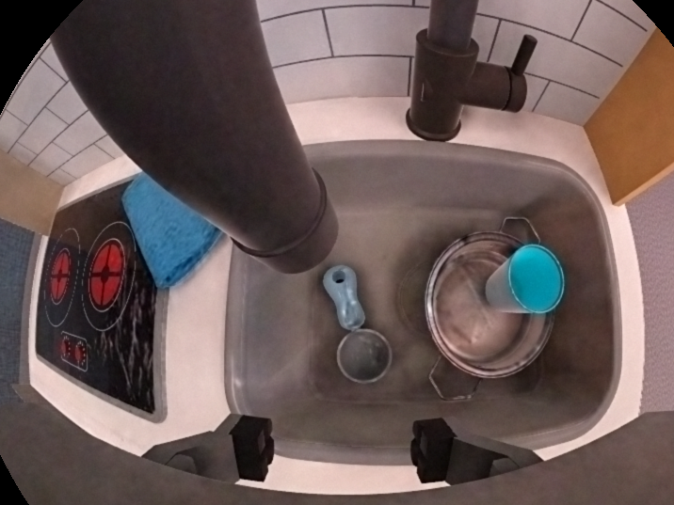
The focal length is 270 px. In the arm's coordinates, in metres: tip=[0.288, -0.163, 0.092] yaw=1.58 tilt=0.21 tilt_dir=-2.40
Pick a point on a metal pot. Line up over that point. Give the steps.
Metal pot: at (476, 325)
Spot straight below the gripper: (363, 384)
Offset right in the picture ≈ 0.085 m
Offset up in the picture ≈ 0.043 m
Picture right, in the arm's axes = (cos(yaw), sin(yaw)) = (cos(1.58), sin(1.58)) = (-0.009, 1.000)
Picture up, in the arm's axes = (-sin(yaw), cos(yaw)) = (-1.000, -0.009)
Move = offset right · picture right + offset up · picture up = 0.085 · (-0.009, 1.000) + 0.043 · (-1.000, -0.009) = (-0.044, 0.085) m
Target = tip + move = (0.288, -0.163) + (-0.044, 0.085) = (0.244, -0.078) m
Length of the move = √((-0.044)² + 0.085²) = 0.096 m
Lined up to begin with (within 0.02 m)? 0.096 ≥ 0.02, so no
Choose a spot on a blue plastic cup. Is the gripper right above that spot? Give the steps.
Blue plastic cup: at (517, 289)
Spot straight below the gripper: (363, 384)
Offset right in the picture ≈ 0.120 m
Offset up in the picture ≈ 0.070 m
Picture right, in the arm's axes = (cos(yaw), sin(yaw)) = (cos(1.58), sin(1.58)) = (-0.009, 1.000)
Picture up, in the arm's axes = (-sin(yaw), cos(yaw)) = (-1.000, -0.009)
Move = offset right · picture right + offset up · picture up = 0.120 · (-0.009, 1.000) + 0.070 · (-1.000, -0.009) = (-0.071, 0.119) m
Target = tip + move = (0.288, -0.163) + (-0.071, 0.119) = (0.217, -0.044) m
Length of the move = √((-0.071)² + 0.119²) = 0.139 m
Lined up (within 0.02 m)? 0.139 ≥ 0.02, so no
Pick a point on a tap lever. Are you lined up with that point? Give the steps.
Tap lever: at (520, 86)
Spot straight below the gripper: (363, 384)
Offset right in the picture ≈ 0.090 m
Offset up in the picture ≈ 0.162 m
Picture right, in the arm's axes = (cos(yaw), sin(yaw)) = (cos(1.58), sin(1.58)) = (-0.009, 1.000)
Picture up, in the arm's axes = (-sin(yaw), cos(yaw)) = (-1.000, -0.009)
Move = offset right · picture right + offset up · picture up = 0.090 · (-0.009, 1.000) + 0.162 · (-1.000, -0.009) = (-0.163, 0.089) m
Target = tip + move = (0.288, -0.163) + (-0.163, 0.089) = (0.125, -0.074) m
Length of the move = √((-0.163)² + 0.089²) = 0.186 m
Lined up (within 0.02 m)? 0.186 ≥ 0.02, so no
